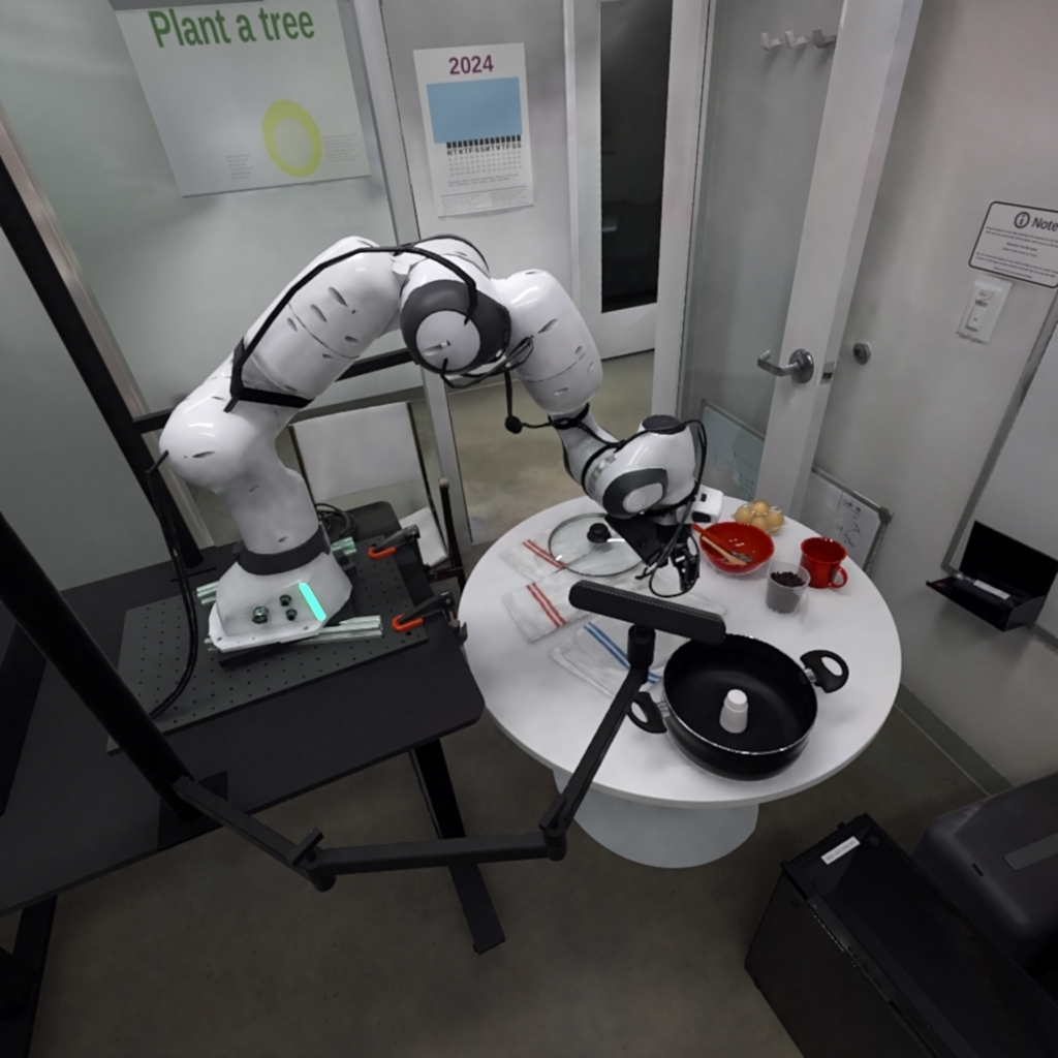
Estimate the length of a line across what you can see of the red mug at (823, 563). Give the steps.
Real size: about 11.3 cm
Edge pixels: (823, 537), (823, 588)
Apparent size = 588 - 537 = 51 px
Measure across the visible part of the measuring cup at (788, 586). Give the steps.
Real size: about 10.9 cm
Edge pixels: (785, 614), (791, 562)
Apparent size = sqrt((791 - 785)^2 + (614 - 562)^2) = 52 px
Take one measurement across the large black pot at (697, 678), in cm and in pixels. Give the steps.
Real size: about 25.1 cm
Edge pixels: (673, 652), (810, 736)
Apparent size = sqrt((810 - 673)^2 + (736 - 652)^2) = 161 px
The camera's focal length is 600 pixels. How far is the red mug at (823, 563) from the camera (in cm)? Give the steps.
Distance from the camera = focal length * real size / apparent size = 600 * 11.3 / 51 = 132.9 cm
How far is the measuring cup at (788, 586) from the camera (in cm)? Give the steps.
Distance from the camera = focal length * real size / apparent size = 600 * 10.9 / 52 = 125.8 cm
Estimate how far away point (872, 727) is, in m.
1.027
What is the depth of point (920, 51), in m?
1.315
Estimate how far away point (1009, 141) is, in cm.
119.4
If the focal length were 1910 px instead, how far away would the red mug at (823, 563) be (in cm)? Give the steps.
Distance from the camera = focal length * real size / apparent size = 1910 * 11.3 / 51 = 423.2 cm
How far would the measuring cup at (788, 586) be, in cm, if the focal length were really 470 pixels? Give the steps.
Distance from the camera = focal length * real size / apparent size = 470 * 10.9 / 52 = 98.5 cm
